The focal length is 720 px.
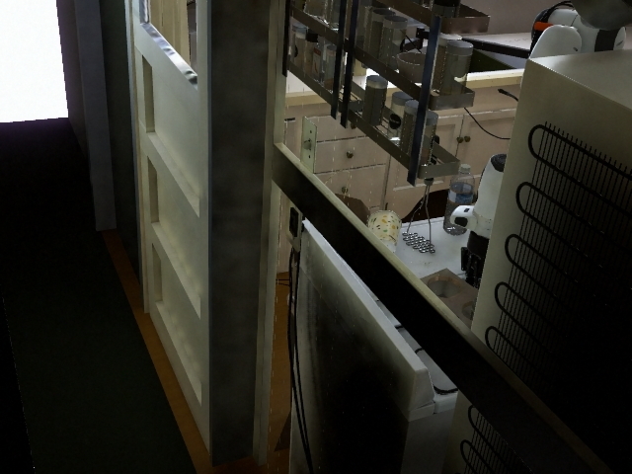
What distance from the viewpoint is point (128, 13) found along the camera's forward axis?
2443mm

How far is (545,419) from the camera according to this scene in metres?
1.034

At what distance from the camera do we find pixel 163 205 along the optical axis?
2618mm

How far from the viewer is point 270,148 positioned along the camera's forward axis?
184.6 cm

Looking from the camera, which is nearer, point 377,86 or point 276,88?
point 377,86

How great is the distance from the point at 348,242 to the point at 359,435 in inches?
19.90

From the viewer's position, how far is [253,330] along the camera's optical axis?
85.98 inches

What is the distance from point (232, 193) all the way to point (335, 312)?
1.441ft

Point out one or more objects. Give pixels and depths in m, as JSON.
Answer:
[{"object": "jar", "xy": [453, 72], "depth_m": 1.170}]

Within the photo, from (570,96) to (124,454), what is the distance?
2.074 metres

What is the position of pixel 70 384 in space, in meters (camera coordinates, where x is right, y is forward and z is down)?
(-0.948, 2.781, 0.571)

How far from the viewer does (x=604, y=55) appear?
41.99 inches

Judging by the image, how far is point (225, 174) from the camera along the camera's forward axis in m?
1.869

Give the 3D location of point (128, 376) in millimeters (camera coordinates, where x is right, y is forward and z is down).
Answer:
(-739, 2843, 552)

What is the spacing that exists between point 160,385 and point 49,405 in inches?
16.08

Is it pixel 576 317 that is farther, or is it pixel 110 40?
pixel 110 40

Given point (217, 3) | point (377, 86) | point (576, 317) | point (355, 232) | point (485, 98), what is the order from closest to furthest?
point (576, 317), point (377, 86), point (355, 232), point (217, 3), point (485, 98)

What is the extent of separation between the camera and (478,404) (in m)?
1.175
